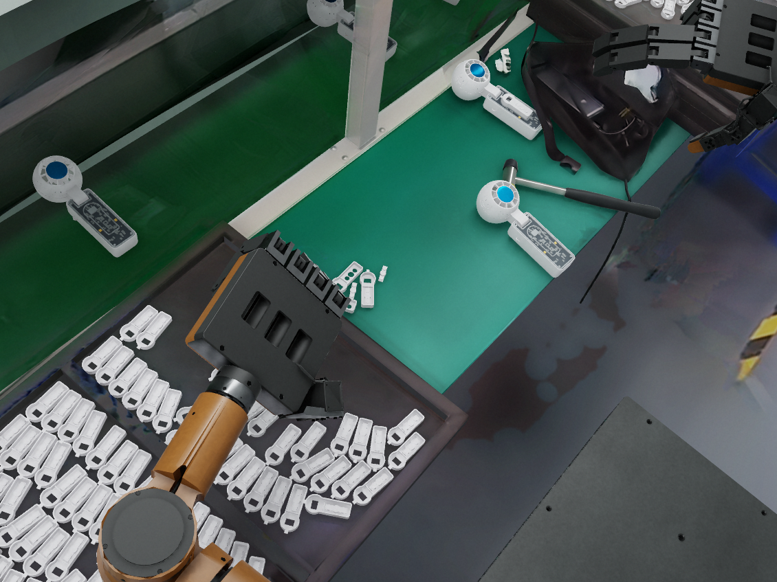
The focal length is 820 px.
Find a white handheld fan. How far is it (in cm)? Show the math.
Position in the image: (499, 210)
Opposite edges: (483, 186), (562, 272)
Size in pixels = √((562 − 483)² + (272 − 186)²) = 117 px
Real size ≈ 17.1 cm
Depth = focal length × real size / size in pixels = 820 × 17.1 / 117 = 119.8 cm
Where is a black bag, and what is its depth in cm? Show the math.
Position in the image: (628, 103)
Opposite edges: (522, 80), (653, 136)
Size in pixels = √((653 − 522)² + (136 − 80)²) = 142 px
Real size ≈ 23.8 cm
Depth = focal length × real size / size in pixels = 820 × 23.8 / 142 = 137.4 cm
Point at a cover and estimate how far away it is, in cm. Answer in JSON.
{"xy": [82, 489], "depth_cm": 92.4}
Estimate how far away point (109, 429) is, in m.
0.97
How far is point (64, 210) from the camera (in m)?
1.14
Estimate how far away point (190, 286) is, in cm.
108.6
